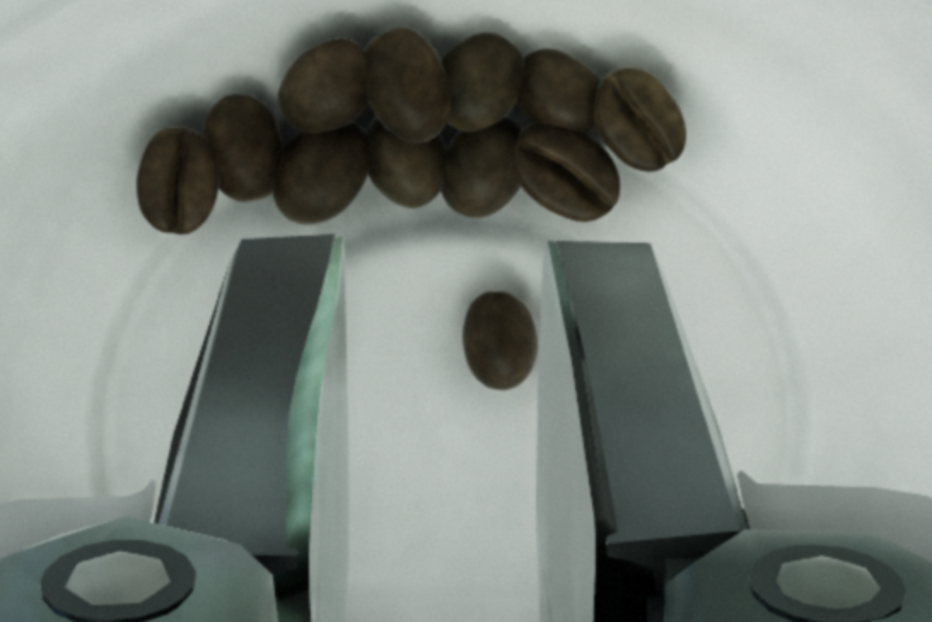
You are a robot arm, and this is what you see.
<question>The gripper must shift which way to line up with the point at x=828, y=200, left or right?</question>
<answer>right</answer>
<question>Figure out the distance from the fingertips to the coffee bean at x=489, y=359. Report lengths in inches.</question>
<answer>2.8 inches</answer>
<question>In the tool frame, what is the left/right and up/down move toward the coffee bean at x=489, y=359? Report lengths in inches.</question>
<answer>right: 0.3 inches, down: 1.1 inches</answer>
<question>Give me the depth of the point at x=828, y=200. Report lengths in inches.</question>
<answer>7.4 inches</answer>
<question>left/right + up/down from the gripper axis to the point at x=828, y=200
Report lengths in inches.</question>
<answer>right: 1.6 inches, down: 0.5 inches</answer>
